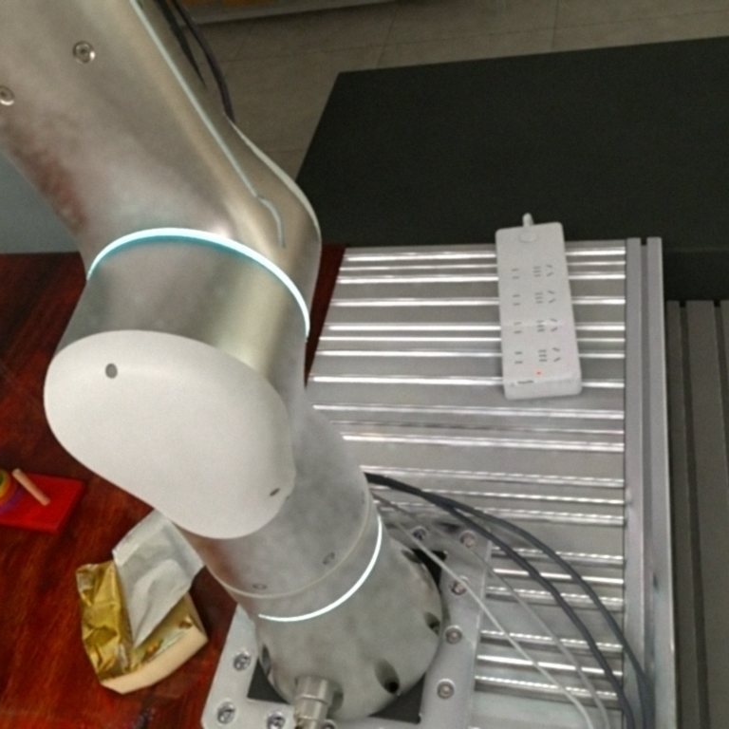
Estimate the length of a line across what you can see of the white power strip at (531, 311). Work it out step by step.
Actual size ≈ 7.7 cm
Edge pixels: (500, 314), (572, 308)
Size in pixels = √((572 - 500)² + (314 - 308)²) = 72 px
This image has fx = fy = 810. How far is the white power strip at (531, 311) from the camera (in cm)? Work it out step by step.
Depth = focal length × actual size / size in pixels = 810 × 7.7 / 72 = 86.6 cm
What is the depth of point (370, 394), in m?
0.893
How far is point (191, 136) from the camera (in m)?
0.385
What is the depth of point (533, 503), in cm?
76.4
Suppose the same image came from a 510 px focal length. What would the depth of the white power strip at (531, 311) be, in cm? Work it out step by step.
Depth = focal length × actual size / size in pixels = 510 × 7.7 / 72 = 54.5 cm
